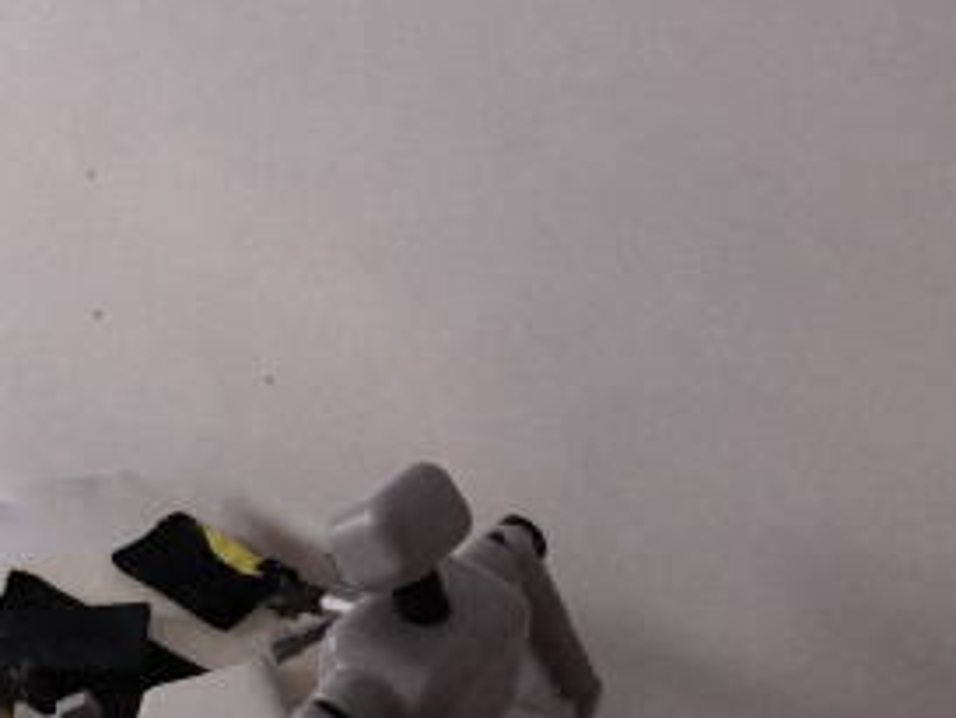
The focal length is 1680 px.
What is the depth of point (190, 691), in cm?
265.8
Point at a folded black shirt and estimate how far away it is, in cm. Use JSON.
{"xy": [197, 576], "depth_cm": 284.8}
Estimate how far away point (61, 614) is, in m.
2.760
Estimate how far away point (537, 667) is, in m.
2.459
